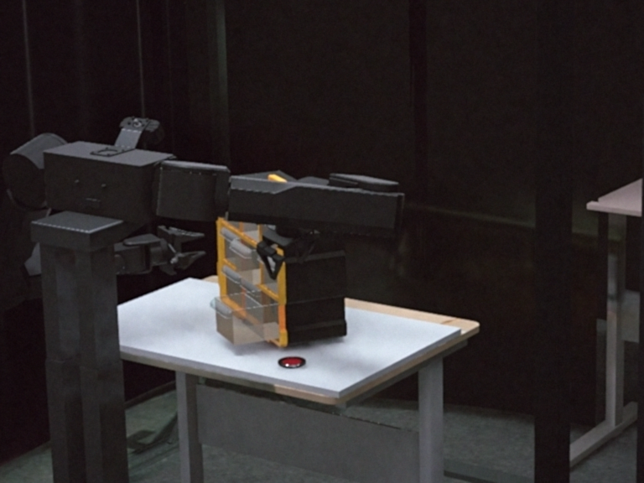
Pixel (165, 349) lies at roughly 4.21 meters from the camera.
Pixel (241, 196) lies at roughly 3.61 meters from the camera.
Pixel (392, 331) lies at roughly 4.29 meters from the camera.
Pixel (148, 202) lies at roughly 3.66 meters from the camera.
